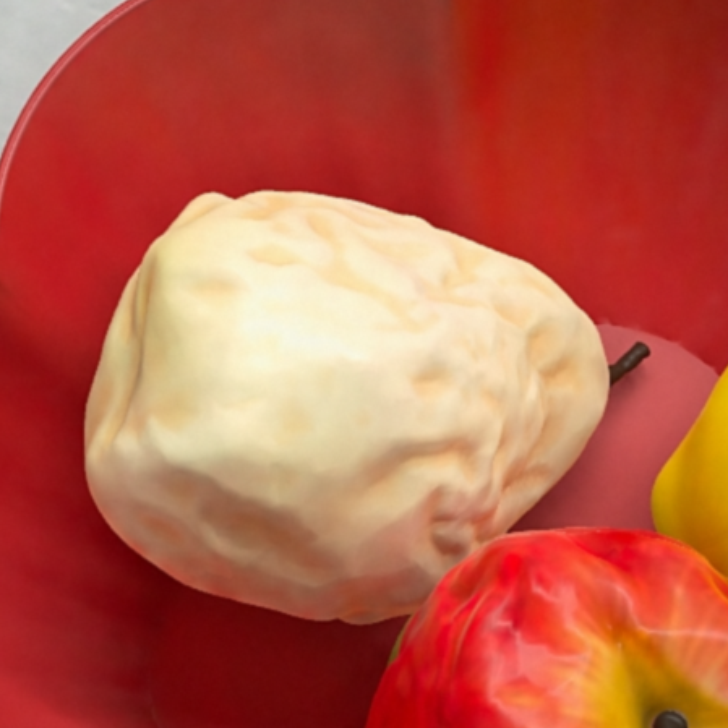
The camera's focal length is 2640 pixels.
I'd like to know the distance between the pale pear at pixel (423, 430) and the spot at (47, 130).
(A) 0.270 m
(B) 0.147 m
(C) 0.080 m
=> (C)
Determine the additional camera distance of the spot at (561, 172) over the pale pear at pixel (423, 430).
(A) 0.011 m
(B) 0.036 m
(C) 0.019 m
(D) 0.066 m
=> (D)
Can you tell how far the spot at (675, 273) is from the camera?
(A) 1.741 m
(B) 0.891 m
(C) 0.233 m
(D) 0.456 m
=> (D)
